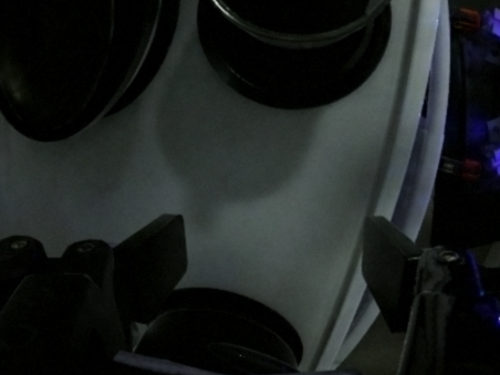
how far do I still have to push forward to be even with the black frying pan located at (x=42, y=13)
13.7 cm
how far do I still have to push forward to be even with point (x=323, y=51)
15.5 cm
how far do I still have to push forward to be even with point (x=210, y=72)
17.4 cm
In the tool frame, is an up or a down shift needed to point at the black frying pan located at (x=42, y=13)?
Up
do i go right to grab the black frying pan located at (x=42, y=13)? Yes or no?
No
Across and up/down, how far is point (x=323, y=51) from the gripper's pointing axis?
3.6 cm right; 11.3 cm up
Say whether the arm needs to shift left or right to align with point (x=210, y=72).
Left
